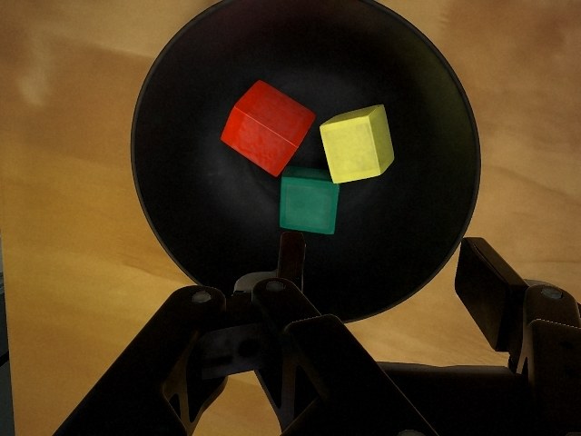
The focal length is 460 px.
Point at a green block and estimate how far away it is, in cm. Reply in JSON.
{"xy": [303, 206], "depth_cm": 26.9}
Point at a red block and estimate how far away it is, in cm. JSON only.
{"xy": [276, 133], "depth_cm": 24.0}
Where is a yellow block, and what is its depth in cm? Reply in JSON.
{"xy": [347, 153], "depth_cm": 24.9}
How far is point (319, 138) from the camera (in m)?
0.276
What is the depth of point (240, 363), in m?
0.117
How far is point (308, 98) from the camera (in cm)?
26.9
